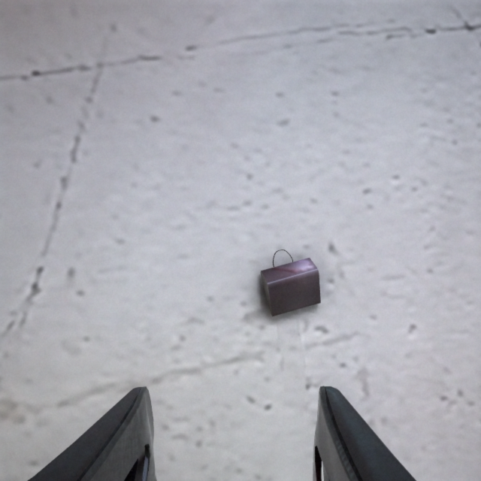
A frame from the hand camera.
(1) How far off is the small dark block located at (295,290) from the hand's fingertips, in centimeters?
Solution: 6.4 centimeters
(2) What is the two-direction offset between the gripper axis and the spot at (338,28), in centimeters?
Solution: 3.8 centimeters to the right / 8.3 centimeters up
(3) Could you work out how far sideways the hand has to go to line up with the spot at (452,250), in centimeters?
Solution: 8.5 centimeters to the right
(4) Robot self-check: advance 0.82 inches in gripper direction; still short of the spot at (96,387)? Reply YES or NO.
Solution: YES
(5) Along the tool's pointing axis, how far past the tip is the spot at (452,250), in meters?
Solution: 0.082 meters
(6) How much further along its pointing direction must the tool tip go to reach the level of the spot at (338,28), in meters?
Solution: 0.113 meters
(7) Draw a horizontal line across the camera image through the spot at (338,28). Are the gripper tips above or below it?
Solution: below
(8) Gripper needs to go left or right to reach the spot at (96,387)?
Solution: left
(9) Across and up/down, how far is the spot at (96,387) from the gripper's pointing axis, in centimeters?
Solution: 5.1 centimeters to the left / 3.6 centimeters down
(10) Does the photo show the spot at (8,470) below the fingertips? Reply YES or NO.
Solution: YES
